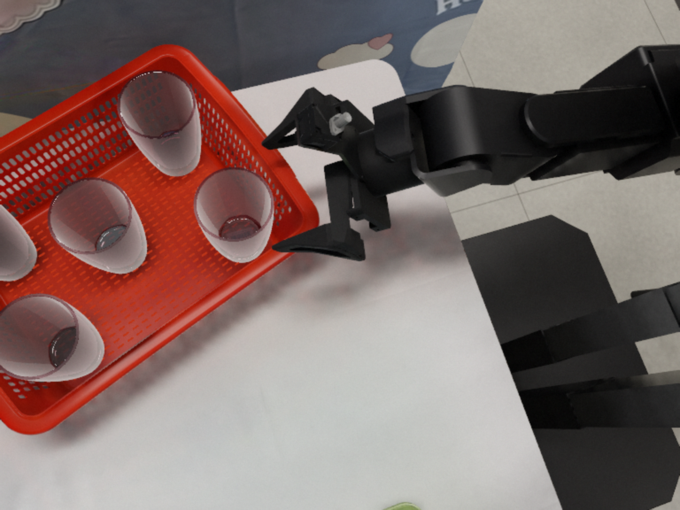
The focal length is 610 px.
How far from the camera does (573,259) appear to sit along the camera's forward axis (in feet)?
4.198

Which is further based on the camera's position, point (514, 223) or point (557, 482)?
point (514, 223)

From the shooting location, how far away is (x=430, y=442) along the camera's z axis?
0.665 meters

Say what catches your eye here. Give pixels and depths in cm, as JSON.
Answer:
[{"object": "purple drinking glass", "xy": [225, 214], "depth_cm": 67.5}]

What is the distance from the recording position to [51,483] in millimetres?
620

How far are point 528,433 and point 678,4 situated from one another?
46.8 cm

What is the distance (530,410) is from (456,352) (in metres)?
0.365

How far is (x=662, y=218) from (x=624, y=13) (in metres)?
0.626

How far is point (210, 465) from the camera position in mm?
638

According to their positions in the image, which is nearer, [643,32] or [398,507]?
[398,507]

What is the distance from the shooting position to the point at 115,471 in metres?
0.628

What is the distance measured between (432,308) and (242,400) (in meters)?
0.239

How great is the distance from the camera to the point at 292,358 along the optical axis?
2.217ft

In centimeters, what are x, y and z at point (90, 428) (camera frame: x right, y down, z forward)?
(-26.2, 18.2, 63.7)

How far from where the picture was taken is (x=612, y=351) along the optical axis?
1233 millimetres

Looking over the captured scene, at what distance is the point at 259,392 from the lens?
0.663 m

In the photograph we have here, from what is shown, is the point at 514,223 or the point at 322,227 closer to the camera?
the point at 322,227

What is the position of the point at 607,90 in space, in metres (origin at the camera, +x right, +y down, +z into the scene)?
(0.225, -0.138, 0.510)
